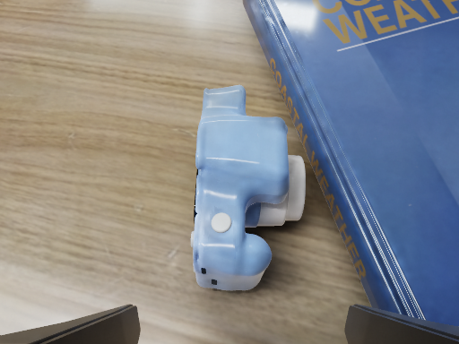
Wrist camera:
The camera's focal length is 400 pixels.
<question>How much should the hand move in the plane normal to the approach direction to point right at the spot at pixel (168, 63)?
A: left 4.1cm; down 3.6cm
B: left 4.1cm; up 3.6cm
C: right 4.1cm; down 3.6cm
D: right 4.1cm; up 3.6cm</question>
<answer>B: left 4.1cm; up 3.6cm</answer>
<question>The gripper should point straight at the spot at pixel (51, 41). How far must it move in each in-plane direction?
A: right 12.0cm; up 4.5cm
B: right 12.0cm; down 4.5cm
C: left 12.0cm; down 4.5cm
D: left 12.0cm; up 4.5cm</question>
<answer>D: left 12.0cm; up 4.5cm</answer>
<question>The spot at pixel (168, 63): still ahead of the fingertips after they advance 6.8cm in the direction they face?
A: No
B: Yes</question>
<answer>B: Yes</answer>
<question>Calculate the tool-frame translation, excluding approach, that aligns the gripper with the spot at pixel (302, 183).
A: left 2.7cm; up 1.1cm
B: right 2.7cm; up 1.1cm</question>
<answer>B: right 2.7cm; up 1.1cm</answer>
